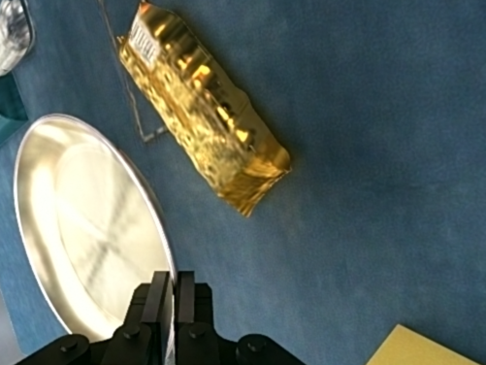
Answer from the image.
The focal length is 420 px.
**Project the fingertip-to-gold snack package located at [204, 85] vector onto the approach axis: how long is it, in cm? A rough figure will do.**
16

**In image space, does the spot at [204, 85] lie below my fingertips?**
no

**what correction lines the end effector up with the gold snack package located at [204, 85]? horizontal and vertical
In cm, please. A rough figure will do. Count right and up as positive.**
(1, 7)

